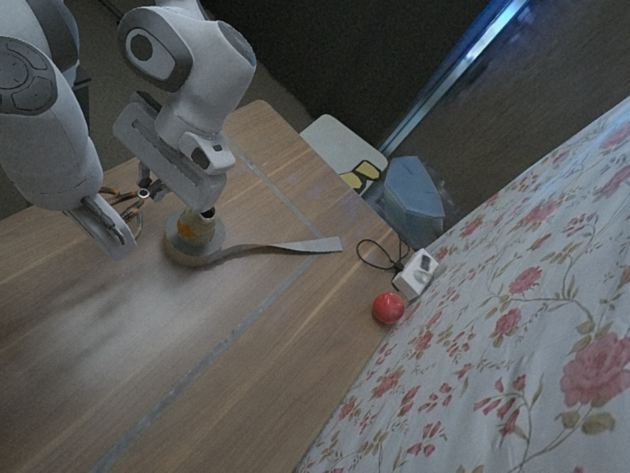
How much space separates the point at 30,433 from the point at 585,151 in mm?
1172

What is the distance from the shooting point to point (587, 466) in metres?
0.313

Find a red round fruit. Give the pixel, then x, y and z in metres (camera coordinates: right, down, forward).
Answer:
(390, 314), at (0.182, 0.188, 0.998)

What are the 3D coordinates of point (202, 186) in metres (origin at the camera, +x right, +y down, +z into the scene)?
(-0.174, -0.077, 0.634)

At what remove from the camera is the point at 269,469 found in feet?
2.557

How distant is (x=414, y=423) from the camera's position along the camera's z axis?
1.939 ft

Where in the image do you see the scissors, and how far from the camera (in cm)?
(140,193), 68.3 cm

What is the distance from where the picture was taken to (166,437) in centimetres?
73.4

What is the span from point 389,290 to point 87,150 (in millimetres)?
844

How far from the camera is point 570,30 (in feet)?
5.516

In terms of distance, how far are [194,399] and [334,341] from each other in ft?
1.105

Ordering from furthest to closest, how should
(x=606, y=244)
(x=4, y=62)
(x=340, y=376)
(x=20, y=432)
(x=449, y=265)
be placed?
(x=449, y=265) → (x=340, y=376) → (x=20, y=432) → (x=606, y=244) → (x=4, y=62)

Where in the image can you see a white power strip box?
[413,269]

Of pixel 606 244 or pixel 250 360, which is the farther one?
pixel 250 360

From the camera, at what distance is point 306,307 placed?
97.9 cm

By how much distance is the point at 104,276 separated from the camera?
820 mm

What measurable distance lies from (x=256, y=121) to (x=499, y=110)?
136.8cm

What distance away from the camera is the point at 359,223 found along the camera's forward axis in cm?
118.3

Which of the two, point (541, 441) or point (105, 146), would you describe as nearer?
point (541, 441)

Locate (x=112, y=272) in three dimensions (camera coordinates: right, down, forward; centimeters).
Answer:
(-40.9, 7.2, 83.1)
